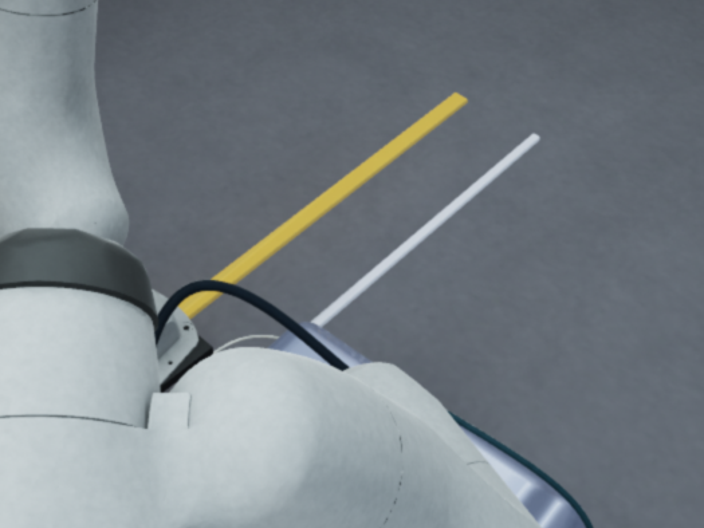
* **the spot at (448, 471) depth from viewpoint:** 575 millimeters.
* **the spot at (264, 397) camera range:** 443 millimeters.
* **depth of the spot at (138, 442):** 435 millimeters.
